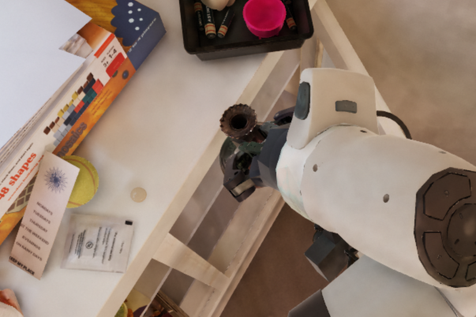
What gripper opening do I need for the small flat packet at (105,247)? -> 80mm
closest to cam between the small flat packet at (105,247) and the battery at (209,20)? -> the small flat packet
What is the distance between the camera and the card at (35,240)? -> 579mm
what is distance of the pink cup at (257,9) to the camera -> 700mm
